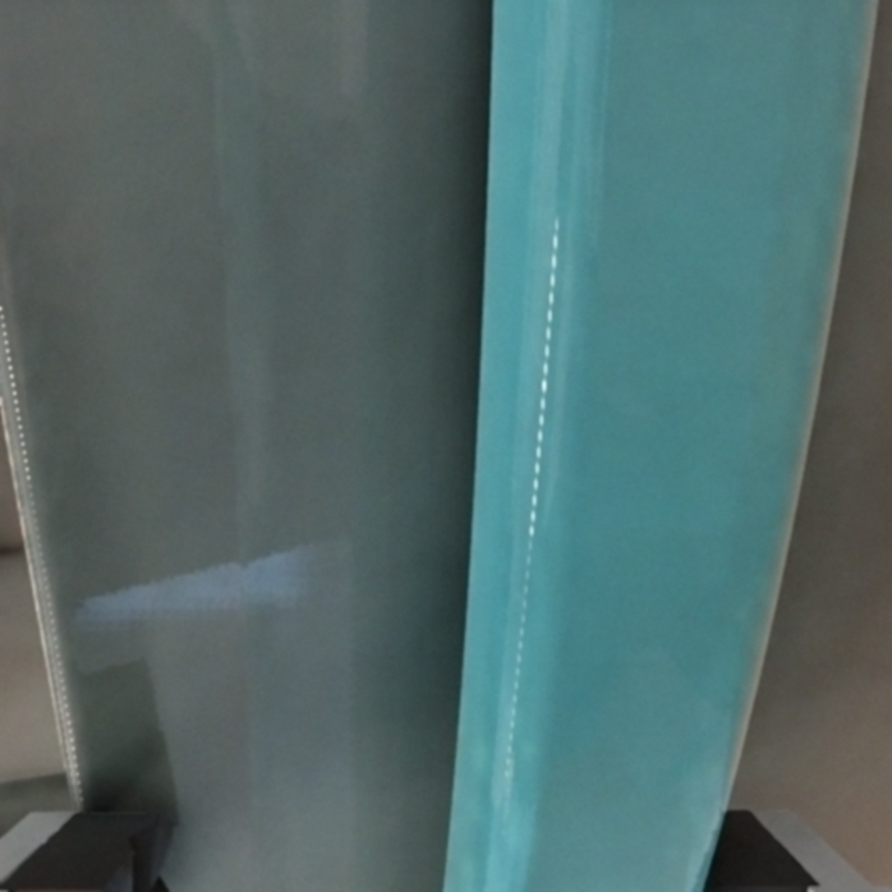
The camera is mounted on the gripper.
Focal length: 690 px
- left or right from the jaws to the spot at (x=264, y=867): left
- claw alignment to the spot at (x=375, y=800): 5 mm to the left; 4 mm up
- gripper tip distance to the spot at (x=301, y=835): 17 mm
